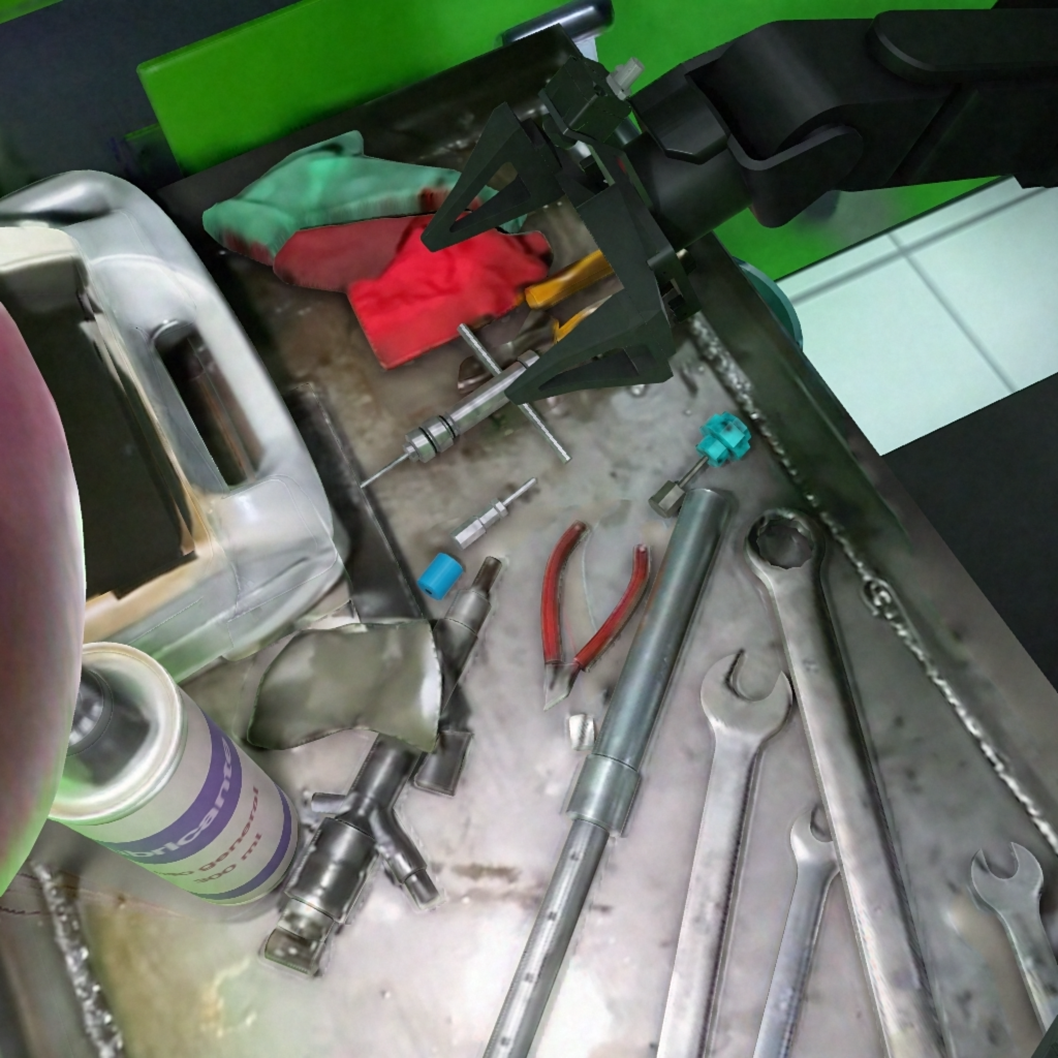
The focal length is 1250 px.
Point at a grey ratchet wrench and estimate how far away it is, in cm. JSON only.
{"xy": [656, 636], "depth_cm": 63.7}
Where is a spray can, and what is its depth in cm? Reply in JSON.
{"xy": [152, 768], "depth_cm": 44.4}
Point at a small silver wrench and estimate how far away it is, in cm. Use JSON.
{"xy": [1021, 890], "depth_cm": 59.5}
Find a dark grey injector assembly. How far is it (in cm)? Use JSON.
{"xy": [311, 884], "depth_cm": 58.8}
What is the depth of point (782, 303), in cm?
129.2
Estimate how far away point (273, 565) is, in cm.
62.4
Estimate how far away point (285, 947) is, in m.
0.579
